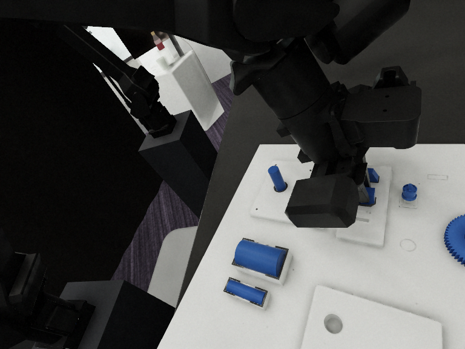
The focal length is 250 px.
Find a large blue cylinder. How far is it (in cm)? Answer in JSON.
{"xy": [270, 255], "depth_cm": 29.2}
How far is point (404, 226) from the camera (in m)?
0.285
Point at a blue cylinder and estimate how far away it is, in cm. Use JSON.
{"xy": [278, 178], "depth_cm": 36.3}
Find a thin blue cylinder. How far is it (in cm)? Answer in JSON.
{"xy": [234, 287], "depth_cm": 30.3}
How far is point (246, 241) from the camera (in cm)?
32.3
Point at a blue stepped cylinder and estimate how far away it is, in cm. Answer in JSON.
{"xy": [408, 189], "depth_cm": 28.4}
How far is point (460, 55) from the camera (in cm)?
44.1
